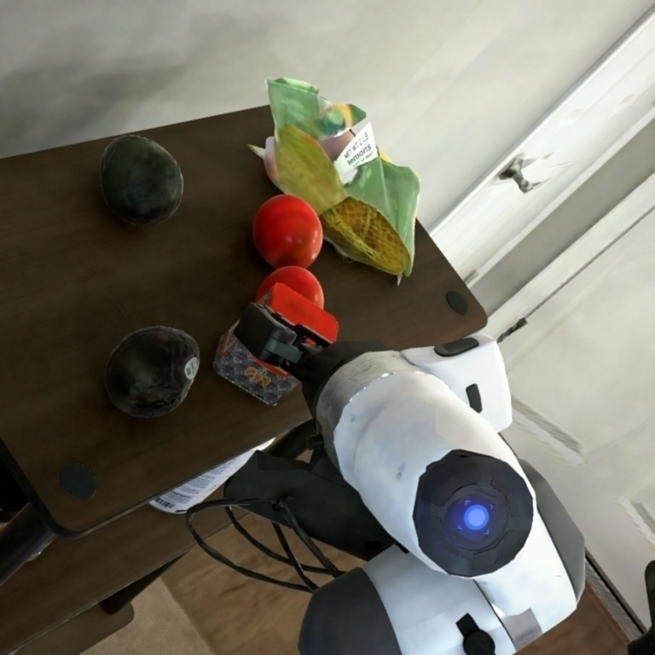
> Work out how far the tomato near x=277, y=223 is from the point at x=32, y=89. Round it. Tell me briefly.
Roughly 0.3 m.
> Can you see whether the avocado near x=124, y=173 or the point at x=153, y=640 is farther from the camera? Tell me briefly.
I'd go with the point at x=153, y=640.
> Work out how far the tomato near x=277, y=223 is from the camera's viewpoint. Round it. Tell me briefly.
That's 1.2 m.
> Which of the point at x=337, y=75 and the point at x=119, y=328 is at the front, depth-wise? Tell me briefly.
The nearer one is the point at x=119, y=328.
